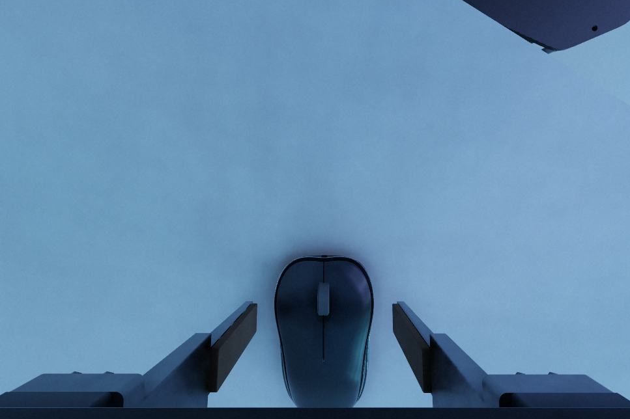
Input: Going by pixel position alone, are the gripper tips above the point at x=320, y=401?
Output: Yes.
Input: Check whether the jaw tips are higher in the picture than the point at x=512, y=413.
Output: Yes.
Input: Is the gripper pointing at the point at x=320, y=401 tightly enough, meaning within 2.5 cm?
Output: No.
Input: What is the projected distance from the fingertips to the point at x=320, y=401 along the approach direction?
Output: 0.5 cm.
